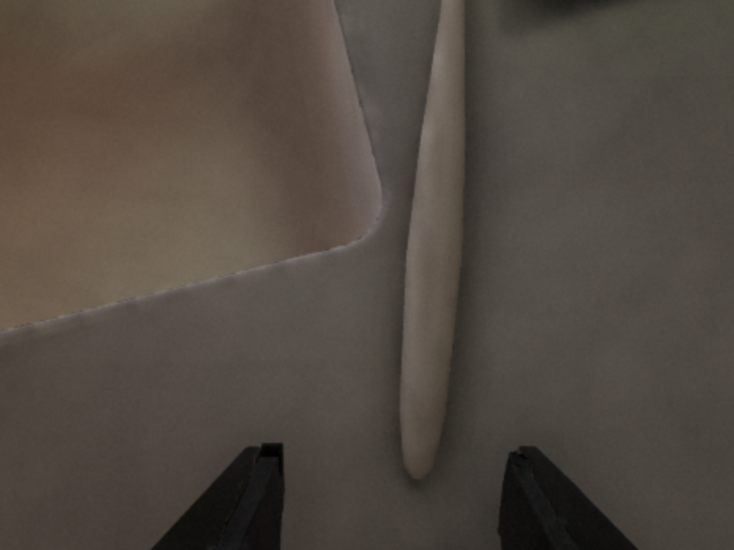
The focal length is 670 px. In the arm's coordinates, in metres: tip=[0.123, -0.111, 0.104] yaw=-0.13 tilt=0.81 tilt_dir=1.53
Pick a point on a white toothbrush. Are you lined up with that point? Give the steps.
White toothbrush: at (437, 205)
Spot straight below the gripper: (406, 480)
Gap right in the picture: about 0.007 m
Gap up in the picture: about 0.056 m
Picture right, in the arm's axes = (cos(yaw), sin(yaw)) = (cos(-0.13), sin(-0.13)) = (0.992, -0.130)
Picture up, in the arm's axes = (-sin(yaw), cos(yaw)) = (0.130, 0.992)
Move = gap right * picture right + gap up * picture up = 0.007 * (0.992, -0.130) + 0.056 * (0.130, 0.992) = (0.014, 0.055) m
Target = tip + move = (0.123, -0.111) + (0.014, 0.055) = (0.137, -0.056) m
Length of the move = sqrt(0.014^2 + 0.055^2) = 0.057 m
Lined up (within 0.02 m)? 0.057 >= 0.02, so no
